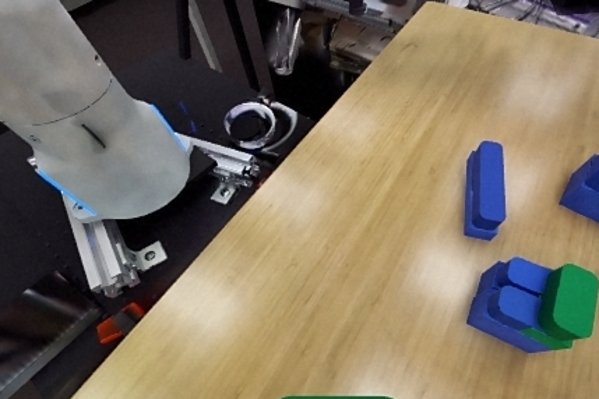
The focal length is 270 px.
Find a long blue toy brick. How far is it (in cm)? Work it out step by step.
Pixel: (492, 197)
Endpoints: (465, 190), (505, 191)
Apparent size = √((505 - 465)² + (191 - 190)²) = 40 px
True size ≈ 4.8 cm
Distance from the camera = focal length · true size / apparent size = 270 · 4.8 / 40 = 32.4 cm
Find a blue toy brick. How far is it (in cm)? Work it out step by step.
Pixel: (489, 313)
Endpoints: (473, 297), (543, 329)
Apparent size = √((543 - 473)² + (329 - 297)²) = 77 px
True size ≈ 6.9 cm
Distance from the camera = focal length · true size / apparent size = 270 · 6.9 / 77 = 24.2 cm
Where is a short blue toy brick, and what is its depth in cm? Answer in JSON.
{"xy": [588, 191], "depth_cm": 31.3}
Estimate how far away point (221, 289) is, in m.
0.30
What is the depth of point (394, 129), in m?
0.42
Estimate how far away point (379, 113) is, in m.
0.44
